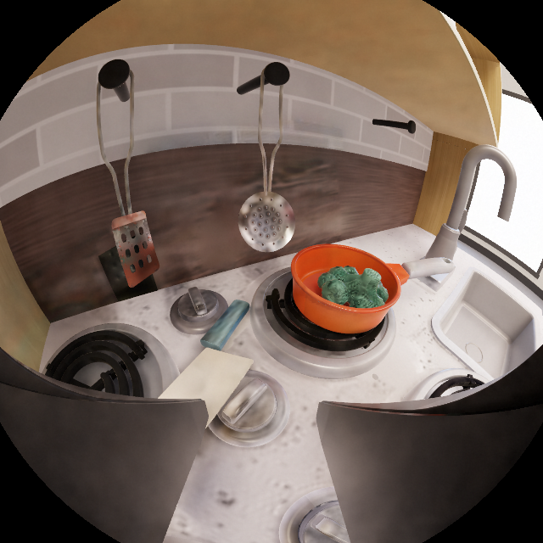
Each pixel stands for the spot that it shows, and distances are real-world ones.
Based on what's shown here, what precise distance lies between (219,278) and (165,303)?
6.4cm

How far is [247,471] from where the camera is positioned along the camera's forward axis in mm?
80

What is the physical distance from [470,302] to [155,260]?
0.48 m

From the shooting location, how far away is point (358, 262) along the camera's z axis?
19.5 cm

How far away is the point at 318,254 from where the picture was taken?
0.645ft

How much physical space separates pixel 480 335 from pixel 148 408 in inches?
16.97

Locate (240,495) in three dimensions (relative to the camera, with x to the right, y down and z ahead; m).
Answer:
(-0.016, 0.118, 0.068)

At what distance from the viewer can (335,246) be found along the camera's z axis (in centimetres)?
19.6

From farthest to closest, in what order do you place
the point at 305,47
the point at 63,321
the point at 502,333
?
the point at 502,333 → the point at 63,321 → the point at 305,47

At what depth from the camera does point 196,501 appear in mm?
61

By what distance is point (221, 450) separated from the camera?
8.9 centimetres

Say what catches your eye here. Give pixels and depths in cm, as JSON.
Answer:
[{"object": "skimmer", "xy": [247, 221], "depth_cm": 15.2}, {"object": "tap spout", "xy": [473, 158], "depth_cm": 14.6}, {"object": "cream kitchen utensil", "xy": [212, 372], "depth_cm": 12.2}, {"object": "stove knob", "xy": [250, 410], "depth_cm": 10.4}, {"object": "perforated kitchen utensil", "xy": [130, 221], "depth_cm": 11.1}]

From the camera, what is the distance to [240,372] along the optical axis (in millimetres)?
123

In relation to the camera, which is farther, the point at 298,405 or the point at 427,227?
the point at 427,227

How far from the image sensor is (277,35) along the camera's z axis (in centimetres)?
8.8

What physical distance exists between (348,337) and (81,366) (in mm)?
205

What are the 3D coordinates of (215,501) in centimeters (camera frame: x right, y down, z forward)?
(-3.0, 12.1, 6.2)

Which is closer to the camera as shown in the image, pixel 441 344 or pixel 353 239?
pixel 441 344
